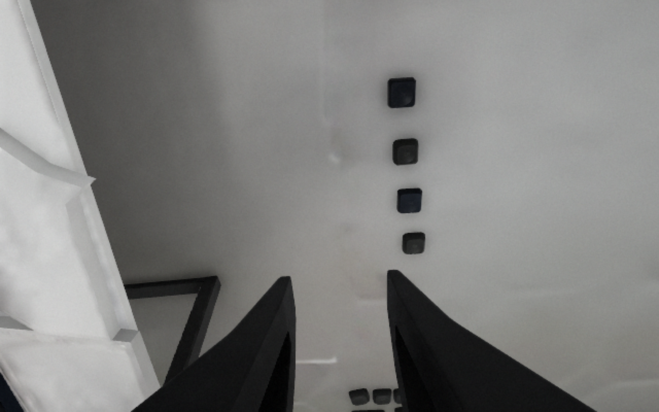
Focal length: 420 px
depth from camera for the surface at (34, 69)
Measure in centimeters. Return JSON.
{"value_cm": 11.6}
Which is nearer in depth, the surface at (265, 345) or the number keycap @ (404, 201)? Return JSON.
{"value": "surface at (265, 345)"}
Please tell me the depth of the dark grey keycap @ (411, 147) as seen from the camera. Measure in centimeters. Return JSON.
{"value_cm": 28.1}
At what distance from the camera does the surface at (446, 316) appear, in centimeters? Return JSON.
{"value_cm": 8.0}
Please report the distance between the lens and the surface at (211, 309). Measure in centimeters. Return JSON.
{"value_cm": 31.6}
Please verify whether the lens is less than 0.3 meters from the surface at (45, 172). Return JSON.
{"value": true}
